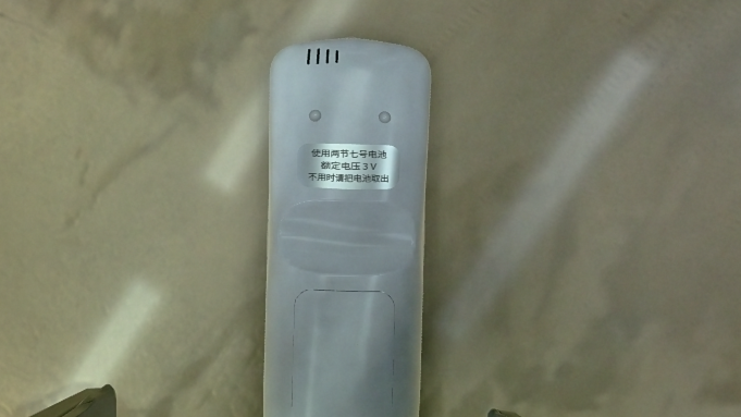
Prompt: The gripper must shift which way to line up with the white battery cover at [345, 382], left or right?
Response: right

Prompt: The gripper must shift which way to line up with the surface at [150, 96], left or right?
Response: left

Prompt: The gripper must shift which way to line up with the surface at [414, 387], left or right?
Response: right

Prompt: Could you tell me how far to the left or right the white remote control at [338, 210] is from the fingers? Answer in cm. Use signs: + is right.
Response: 0.9

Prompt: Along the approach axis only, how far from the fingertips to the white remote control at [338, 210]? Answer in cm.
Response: 5.8

